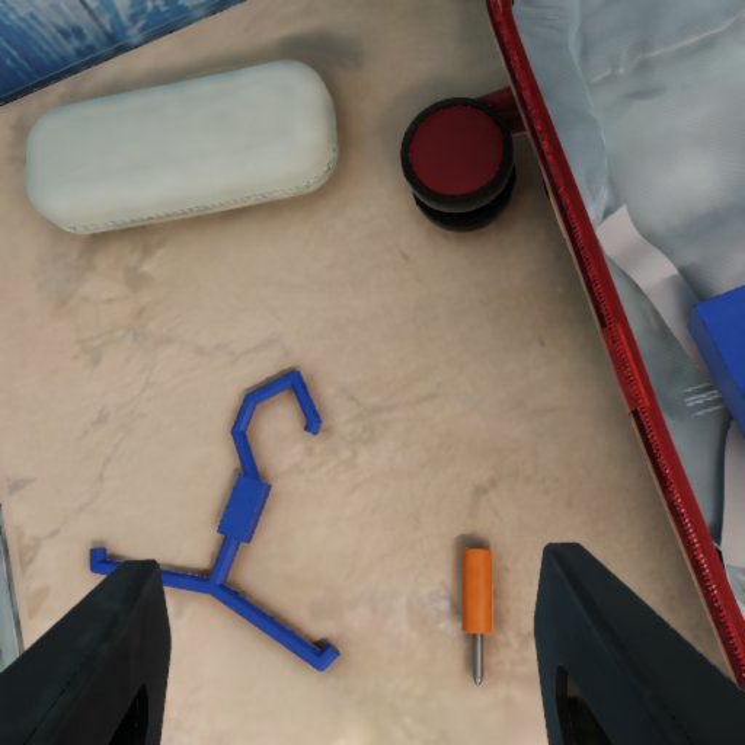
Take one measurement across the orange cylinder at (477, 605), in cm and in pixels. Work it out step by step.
True size ≈ 6.2 cm
Edge pixels: (477, 548), (477, 685)
Size in the image = 685 − 548 = 137 px
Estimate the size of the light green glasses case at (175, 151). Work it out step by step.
True size ≈ 17.5 cm
Edge pixels: (26, 182), (335, 118)
Size in the image = √((335 − 26)² + (182 − 118)²) = 316 px
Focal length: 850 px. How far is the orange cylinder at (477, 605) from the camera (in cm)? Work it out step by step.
Distance from the camera = focal length × true size ÷ size in the image = 850 × 6.2 ÷ 137 = 38.5 cm
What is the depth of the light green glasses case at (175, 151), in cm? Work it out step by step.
Distance from the camera = focal length × true size ÷ size in the image = 850 × 17.5 ÷ 316 = 47.1 cm
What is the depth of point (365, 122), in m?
0.487
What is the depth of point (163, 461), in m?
0.463
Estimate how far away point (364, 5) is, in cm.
50.7
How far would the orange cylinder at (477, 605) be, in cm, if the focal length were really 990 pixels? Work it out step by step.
Distance from the camera = focal length × true size ÷ size in the image = 990 × 6.2 ÷ 137 = 44.8 cm
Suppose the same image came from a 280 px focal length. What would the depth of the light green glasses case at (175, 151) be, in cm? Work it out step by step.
Distance from the camera = focal length × true size ÷ size in the image = 280 × 17.5 ÷ 316 = 15.5 cm
